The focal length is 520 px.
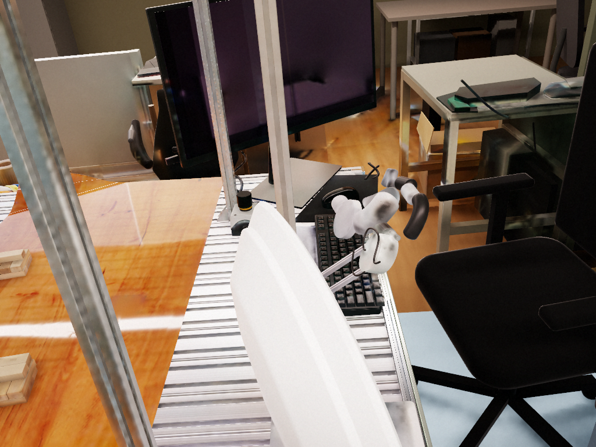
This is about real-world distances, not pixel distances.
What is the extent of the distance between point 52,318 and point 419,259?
170.4 cm

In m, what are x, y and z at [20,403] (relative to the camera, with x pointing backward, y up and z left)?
(-0.877, -0.304, 0.470)

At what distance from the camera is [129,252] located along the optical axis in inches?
49.55

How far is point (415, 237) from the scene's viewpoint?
0.783 meters

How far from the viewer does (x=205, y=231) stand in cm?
131.5

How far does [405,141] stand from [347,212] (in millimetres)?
1830

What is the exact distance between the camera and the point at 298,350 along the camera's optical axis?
15.68 inches

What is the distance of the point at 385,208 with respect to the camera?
30.26 inches

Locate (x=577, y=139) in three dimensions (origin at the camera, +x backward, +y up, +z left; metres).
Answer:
(-1.428, 0.230, -0.769)

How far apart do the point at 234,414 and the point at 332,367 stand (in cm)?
50.4

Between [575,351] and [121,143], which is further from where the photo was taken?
[121,143]

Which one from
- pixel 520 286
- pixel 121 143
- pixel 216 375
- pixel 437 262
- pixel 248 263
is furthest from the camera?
pixel 121 143

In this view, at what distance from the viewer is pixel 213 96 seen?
1.191 meters

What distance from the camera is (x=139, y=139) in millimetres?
2506

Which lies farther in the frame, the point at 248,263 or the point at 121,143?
the point at 121,143

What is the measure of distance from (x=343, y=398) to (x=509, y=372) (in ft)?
3.081

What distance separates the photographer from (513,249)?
1.555 metres

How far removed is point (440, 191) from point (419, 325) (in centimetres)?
70.8

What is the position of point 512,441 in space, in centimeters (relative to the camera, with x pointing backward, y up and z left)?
(-156.1, -65.6, -64.6)

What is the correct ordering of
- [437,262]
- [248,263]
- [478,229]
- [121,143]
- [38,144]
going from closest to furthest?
[38,144] → [248,263] → [437,262] → [478,229] → [121,143]

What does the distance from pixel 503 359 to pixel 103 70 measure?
8.311 ft

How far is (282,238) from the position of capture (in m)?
0.440

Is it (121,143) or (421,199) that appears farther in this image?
(121,143)
